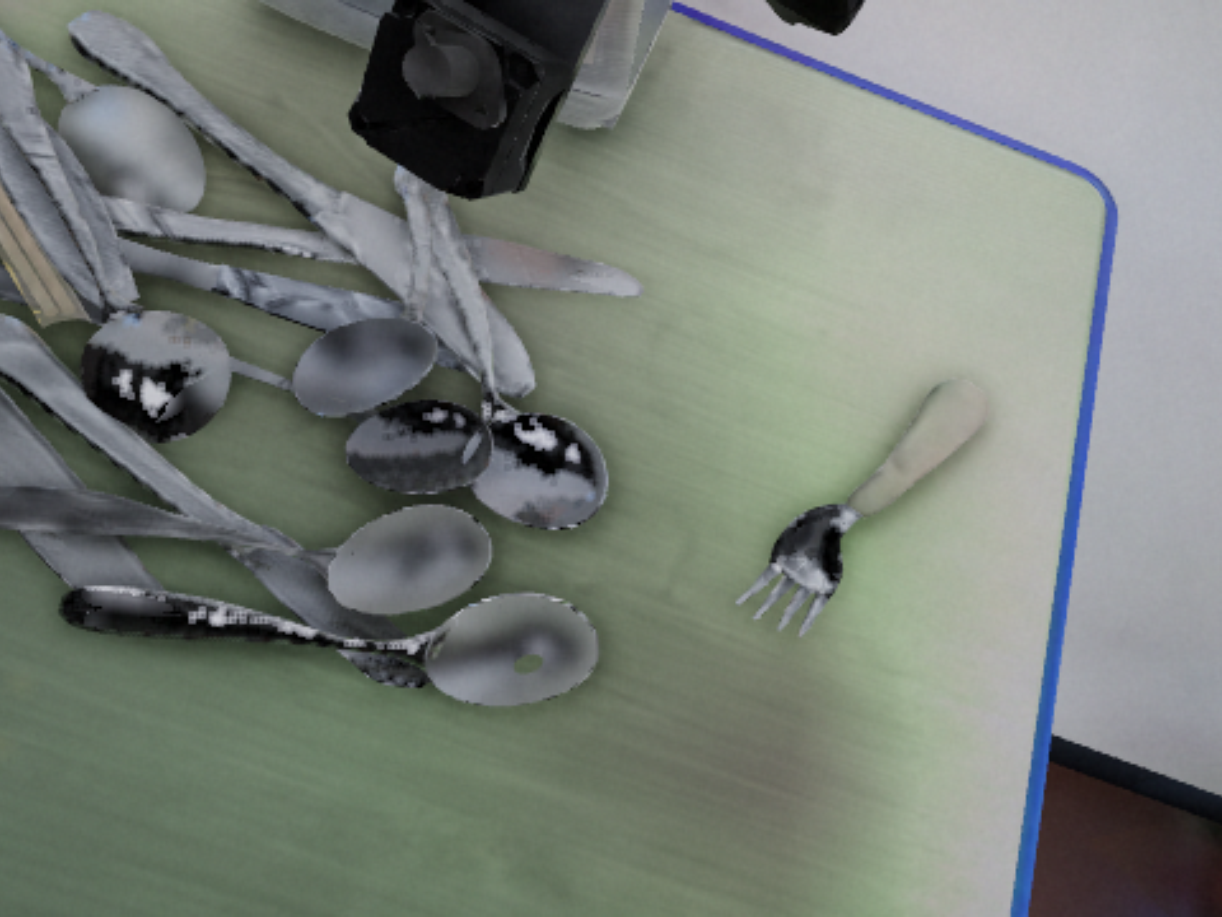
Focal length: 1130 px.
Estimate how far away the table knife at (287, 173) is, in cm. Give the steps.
Physical size ≈ 16.4 cm
Endpoints: (82, 15), (414, 270)
Apparent size = √((414 − 82)² + (270 − 15)²) = 419 px
Distance = focal length × physical size / apparent size = 1130 × 16.4 / 419 = 44.2 cm
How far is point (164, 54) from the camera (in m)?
0.436
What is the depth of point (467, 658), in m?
0.361
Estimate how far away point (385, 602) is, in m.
0.361
